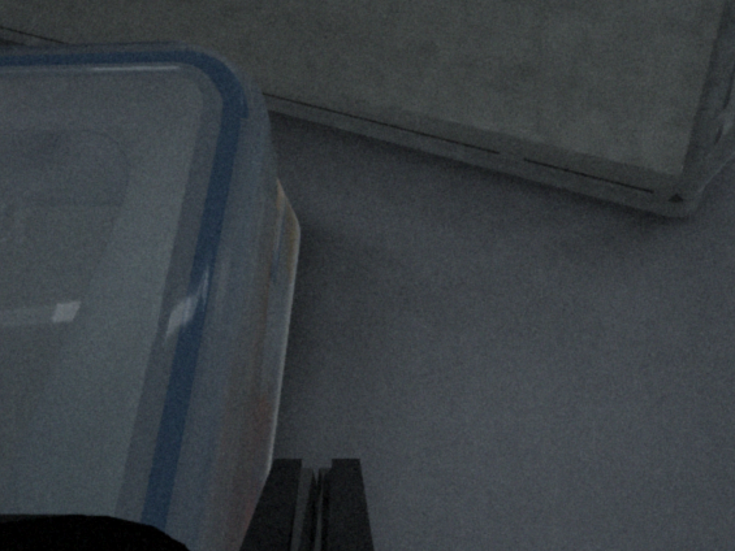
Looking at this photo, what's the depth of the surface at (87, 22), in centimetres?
Approximately 19.9 centimetres

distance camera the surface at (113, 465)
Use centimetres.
Approximately 8.6 centimetres

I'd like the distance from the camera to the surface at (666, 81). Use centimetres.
Approximately 16.2 centimetres

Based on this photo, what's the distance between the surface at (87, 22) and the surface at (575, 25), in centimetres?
Approximately 17.1 centimetres

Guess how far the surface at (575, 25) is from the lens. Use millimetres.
Approximately 173 millimetres

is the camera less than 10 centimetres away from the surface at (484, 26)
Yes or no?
No

